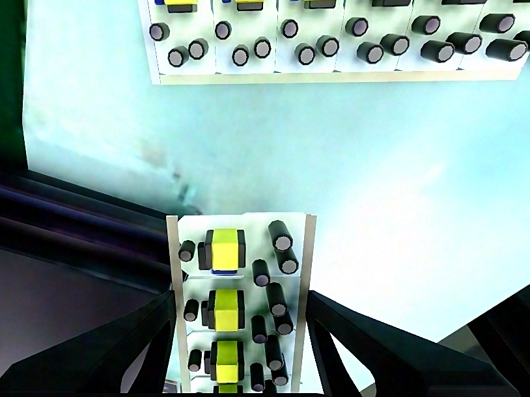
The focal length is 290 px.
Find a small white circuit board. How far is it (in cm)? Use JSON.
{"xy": [214, 301], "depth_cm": 12.5}
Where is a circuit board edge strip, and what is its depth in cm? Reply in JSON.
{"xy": [305, 283], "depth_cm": 13.1}
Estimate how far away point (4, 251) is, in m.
0.158
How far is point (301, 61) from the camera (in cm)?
13.0
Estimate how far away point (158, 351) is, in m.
0.116
